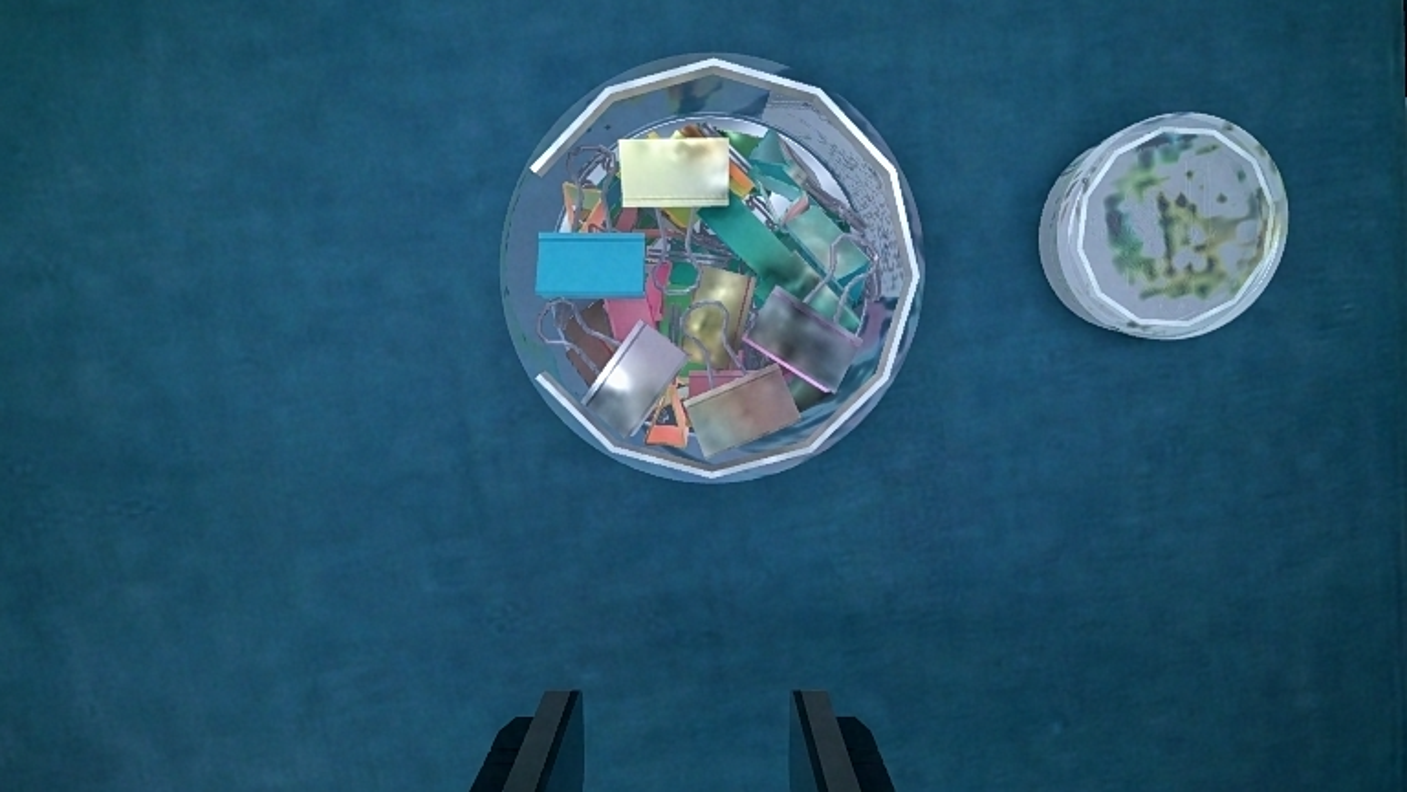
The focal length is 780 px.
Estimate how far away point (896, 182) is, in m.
0.177
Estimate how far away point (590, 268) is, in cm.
18.4
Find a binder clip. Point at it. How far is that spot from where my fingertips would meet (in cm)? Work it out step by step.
Where the fingertips would meet: pixel (685, 748), depth ~ 15.1 cm
Binder clip: pixel (585, 261), depth ~ 18.5 cm
Ahead = object depth - fingertip depth = 18.5 - 15.1 = 3.4 cm
Right of the fingertips ~ -2.4 cm
Down from the fingertips ~ -10.0 cm
Distance = sqrt(ahead**2 + right**2 + down**2) = sqrt(3.4**2 + (-2.4)**2 + (-10.0)**2) = 10.8 cm
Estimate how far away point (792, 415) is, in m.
0.187
